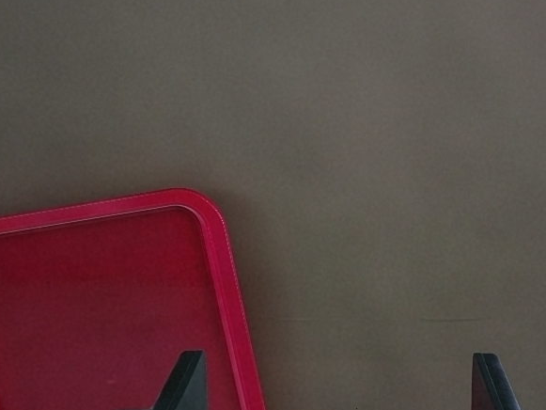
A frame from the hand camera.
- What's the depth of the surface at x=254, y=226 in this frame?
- about 60cm
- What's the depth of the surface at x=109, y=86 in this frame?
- about 57cm
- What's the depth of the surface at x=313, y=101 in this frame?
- about 56cm
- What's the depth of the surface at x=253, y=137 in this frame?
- about 57cm
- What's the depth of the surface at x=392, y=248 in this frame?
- about 59cm
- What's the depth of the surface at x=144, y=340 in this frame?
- about 63cm
